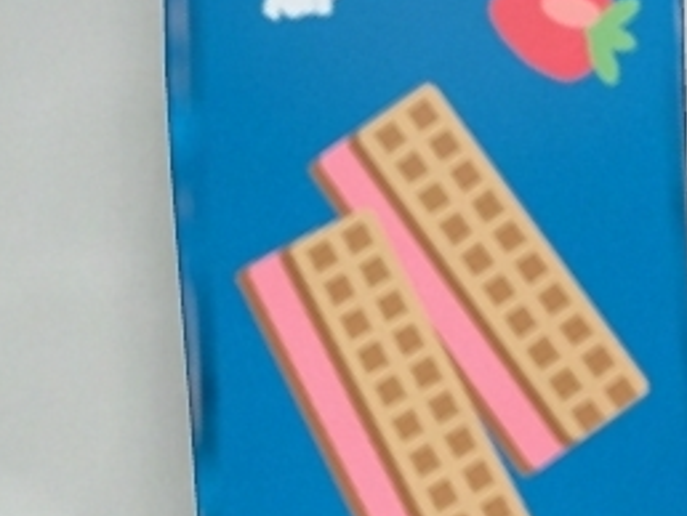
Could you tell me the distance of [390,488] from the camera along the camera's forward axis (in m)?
0.079

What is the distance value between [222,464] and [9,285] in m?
0.063

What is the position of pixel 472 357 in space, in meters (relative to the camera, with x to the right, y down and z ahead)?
(0.013, 0.010, 0.079)

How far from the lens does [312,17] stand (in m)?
0.085

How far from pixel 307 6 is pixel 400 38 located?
0.010 m

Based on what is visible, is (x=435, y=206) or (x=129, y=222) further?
(x=129, y=222)

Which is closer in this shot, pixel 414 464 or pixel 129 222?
pixel 414 464

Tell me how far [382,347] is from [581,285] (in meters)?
0.021

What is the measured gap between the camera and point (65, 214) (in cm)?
12.7

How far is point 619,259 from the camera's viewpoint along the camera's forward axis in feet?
0.261

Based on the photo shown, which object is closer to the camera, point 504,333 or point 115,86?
point 504,333

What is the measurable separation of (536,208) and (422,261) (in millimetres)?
13

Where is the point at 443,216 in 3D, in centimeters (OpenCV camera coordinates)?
(1.0, -0.4, 8.1)

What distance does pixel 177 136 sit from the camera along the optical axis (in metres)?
0.085

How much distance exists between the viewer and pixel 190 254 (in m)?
0.083

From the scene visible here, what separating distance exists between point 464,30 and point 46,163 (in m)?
0.074

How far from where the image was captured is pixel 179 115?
0.085 m

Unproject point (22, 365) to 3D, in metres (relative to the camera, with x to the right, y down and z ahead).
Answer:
(-0.049, 0.017, 0.125)

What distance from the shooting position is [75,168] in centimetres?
12.8

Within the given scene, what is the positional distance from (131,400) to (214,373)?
4.7 centimetres

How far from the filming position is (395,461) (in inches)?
3.10
